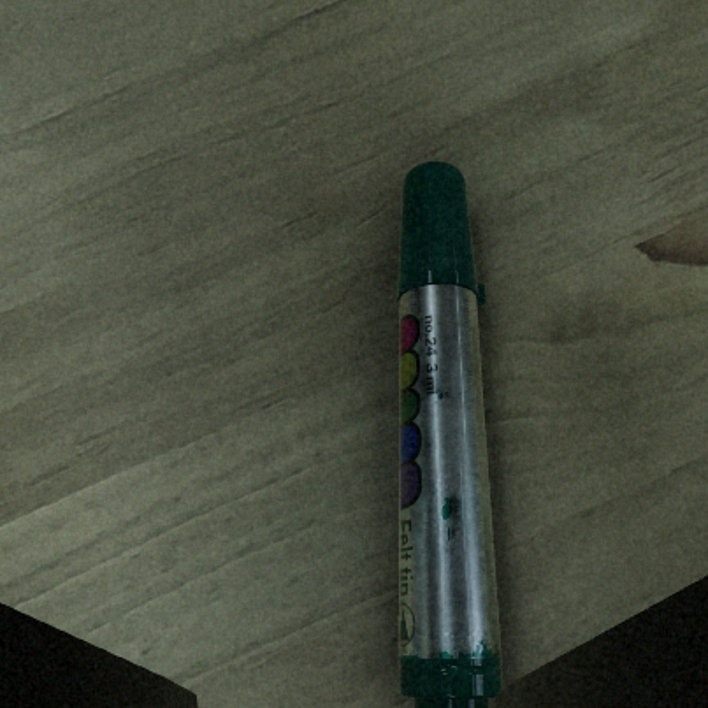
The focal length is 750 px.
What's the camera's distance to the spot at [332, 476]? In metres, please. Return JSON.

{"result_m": 0.166}

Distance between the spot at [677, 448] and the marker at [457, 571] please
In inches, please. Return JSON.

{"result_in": 2.3}

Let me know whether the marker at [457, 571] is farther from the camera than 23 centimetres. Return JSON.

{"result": false}

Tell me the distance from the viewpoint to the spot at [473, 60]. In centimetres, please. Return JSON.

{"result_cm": 20.0}

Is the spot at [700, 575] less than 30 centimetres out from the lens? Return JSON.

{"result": true}

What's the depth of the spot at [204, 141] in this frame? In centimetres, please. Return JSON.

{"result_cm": 19.9}

